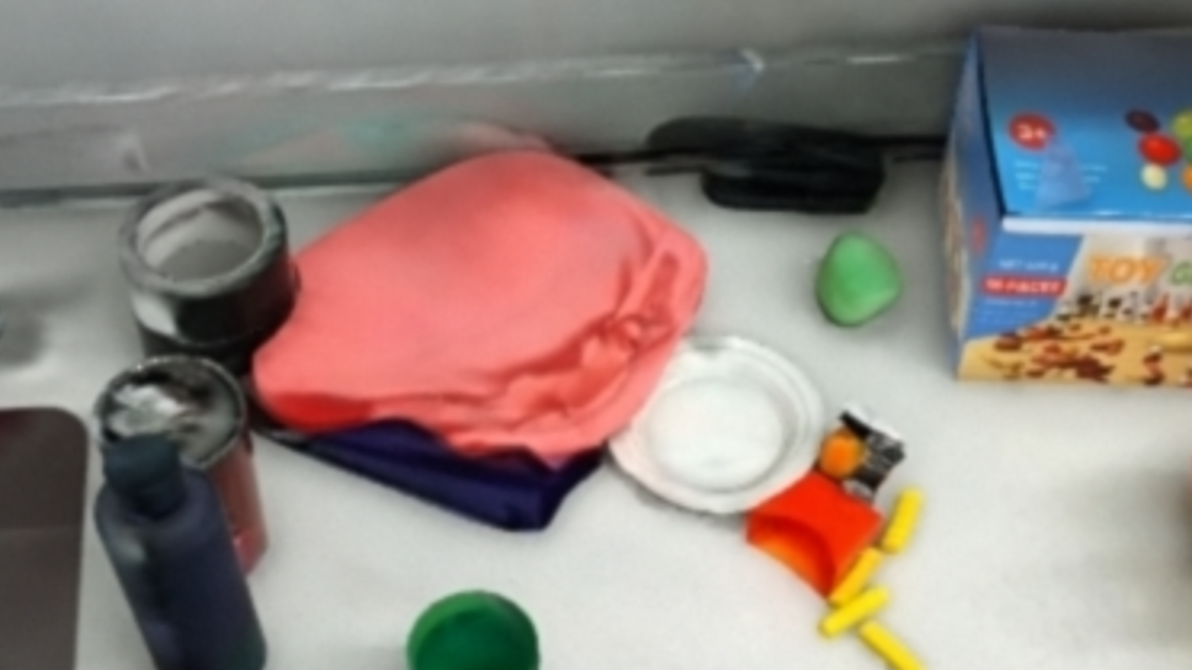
[request] Could you tell me whether the black cylinder at 181,213 would fit into a gap 23 centimeters wide? Write 1 for yes and 0 for no.
[reply] 1
[request] Find the distance between the coral pink cloth at 402,302 and the camera.
[reply] 126 centimeters.
[request] how far apart the black cylinder at 181,213 and the coral pink cloth at 402,302
[reply] I'd say 17 centimeters.
[request] Estimate the camera's range to the black cylinder at 181,213.
[reply] It's about 125 centimeters away.
